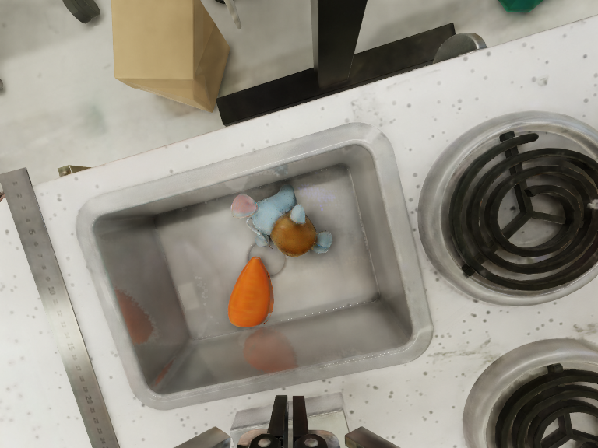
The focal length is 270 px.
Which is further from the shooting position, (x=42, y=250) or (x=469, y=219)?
(x=42, y=250)

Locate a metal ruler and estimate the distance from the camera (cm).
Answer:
[22,206], 21.6 cm

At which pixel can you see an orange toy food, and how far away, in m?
(251, 297), 0.263 m

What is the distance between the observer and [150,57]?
57.3 centimetres

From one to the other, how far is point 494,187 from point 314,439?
184 mm

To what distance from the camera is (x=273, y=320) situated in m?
0.283

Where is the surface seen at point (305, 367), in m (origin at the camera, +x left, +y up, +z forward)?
(-0.005, -0.115, 0.216)

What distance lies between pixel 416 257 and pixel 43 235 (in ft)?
0.960

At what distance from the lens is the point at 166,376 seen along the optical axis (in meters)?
0.244

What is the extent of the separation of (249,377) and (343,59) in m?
0.581

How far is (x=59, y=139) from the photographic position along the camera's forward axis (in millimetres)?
795

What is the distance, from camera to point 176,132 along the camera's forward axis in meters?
0.768

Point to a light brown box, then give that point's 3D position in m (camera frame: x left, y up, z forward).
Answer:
(158, 44), at (0.296, 0.378, 0.569)

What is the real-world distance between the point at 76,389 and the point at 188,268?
0.132 m

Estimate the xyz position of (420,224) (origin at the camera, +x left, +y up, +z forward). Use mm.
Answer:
(-86, 0, 192)

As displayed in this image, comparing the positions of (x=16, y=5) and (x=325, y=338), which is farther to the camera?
(x=16, y=5)

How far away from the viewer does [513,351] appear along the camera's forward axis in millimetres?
202

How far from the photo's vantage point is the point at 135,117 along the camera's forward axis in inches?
30.36

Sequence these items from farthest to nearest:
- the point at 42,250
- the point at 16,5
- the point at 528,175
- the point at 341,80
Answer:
the point at 16,5, the point at 341,80, the point at 42,250, the point at 528,175

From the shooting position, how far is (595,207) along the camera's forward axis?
0.170 metres
